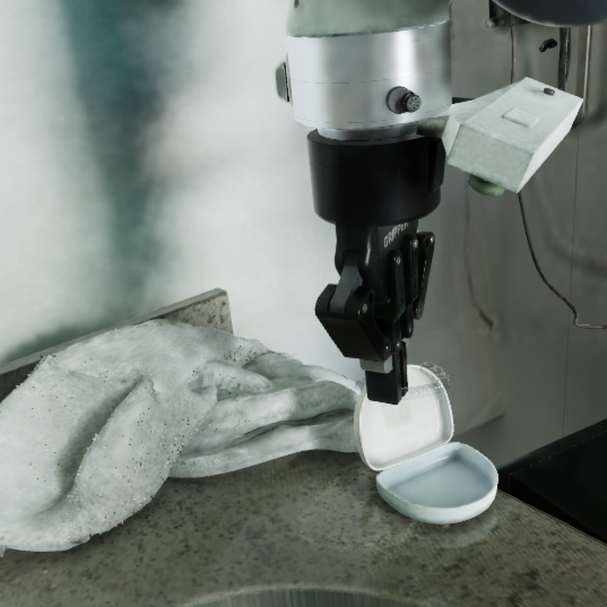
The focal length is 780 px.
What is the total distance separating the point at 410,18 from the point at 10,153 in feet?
1.135

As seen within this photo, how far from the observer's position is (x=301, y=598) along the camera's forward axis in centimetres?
47.4

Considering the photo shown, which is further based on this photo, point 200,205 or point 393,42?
point 200,205

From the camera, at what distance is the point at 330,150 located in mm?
415

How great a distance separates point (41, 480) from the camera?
547 millimetres

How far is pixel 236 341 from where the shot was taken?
2.066 ft

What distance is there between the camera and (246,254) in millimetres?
754

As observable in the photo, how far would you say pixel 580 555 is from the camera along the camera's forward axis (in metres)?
0.477

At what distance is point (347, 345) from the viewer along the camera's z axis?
1.477 feet

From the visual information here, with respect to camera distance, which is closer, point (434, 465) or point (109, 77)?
point (434, 465)

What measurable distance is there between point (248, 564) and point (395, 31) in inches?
13.02

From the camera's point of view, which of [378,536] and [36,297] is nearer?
[378,536]

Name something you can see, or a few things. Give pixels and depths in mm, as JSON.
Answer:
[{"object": "clear aligner", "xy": [439, 373], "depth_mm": 515}, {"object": "light grey towel", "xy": [178, 381], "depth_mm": 554}, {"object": "white dental aligner case", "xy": [448, 475], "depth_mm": 562}]

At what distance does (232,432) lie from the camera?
0.589 metres

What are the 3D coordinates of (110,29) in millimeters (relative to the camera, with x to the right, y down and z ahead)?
(-152, -215, 616)

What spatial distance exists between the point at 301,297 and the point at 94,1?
13.63 inches

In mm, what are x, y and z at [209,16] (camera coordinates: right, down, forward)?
(-80, -245, 668)

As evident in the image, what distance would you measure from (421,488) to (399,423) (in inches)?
1.98
